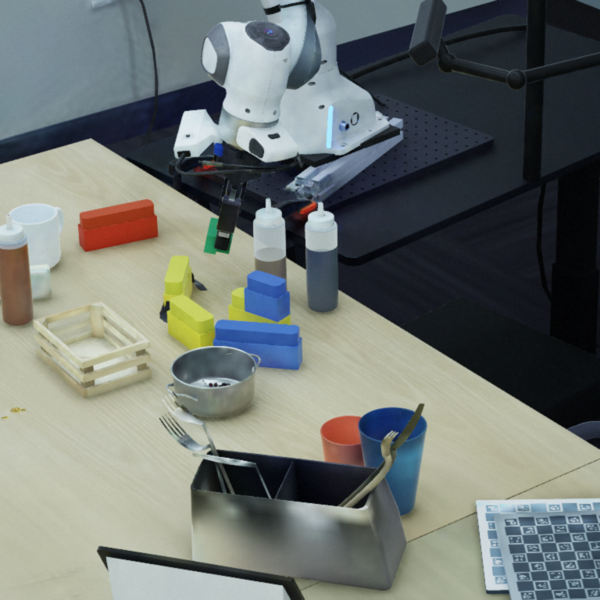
How far off is the red toy block @ (x=141, y=220) from whoever took this picture?
Answer: Approximately 3.5 m
How far off is the metal fork @ (x=189, y=441) from whoever took this picture?
Answer: Approximately 2.7 m
How far off is the metal pot @ (x=194, y=393) from whoever took this picture?
Answer: Approximately 3.0 m
How far off is the bottle @ (x=315, y=245) from whoever took this picture?
Answer: Approximately 3.2 m
How far off is the wooden basket @ (x=98, y=357) from whoever took this picture?
Answer: Approximately 3.0 m
